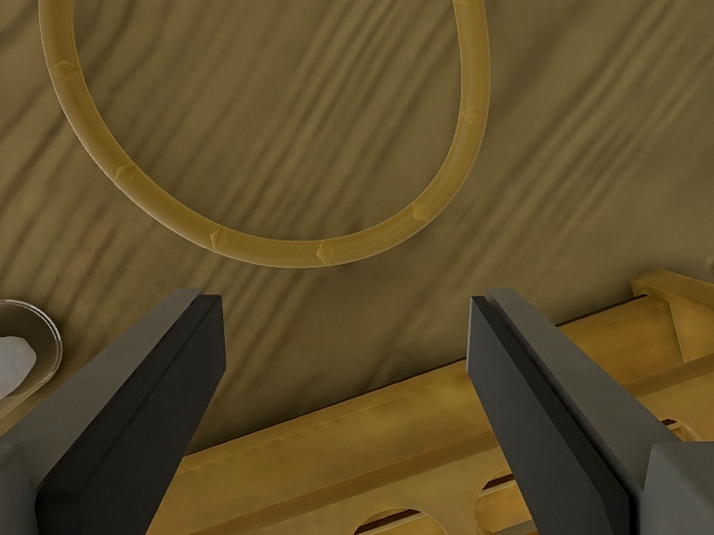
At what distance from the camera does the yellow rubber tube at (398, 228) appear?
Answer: That's 0.177 m.
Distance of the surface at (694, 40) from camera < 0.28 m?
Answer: Yes.
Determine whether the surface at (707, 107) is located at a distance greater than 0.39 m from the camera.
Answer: No.
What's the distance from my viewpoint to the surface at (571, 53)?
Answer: 0.180 m from the camera.
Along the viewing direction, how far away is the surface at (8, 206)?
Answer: It's 0.178 m away.
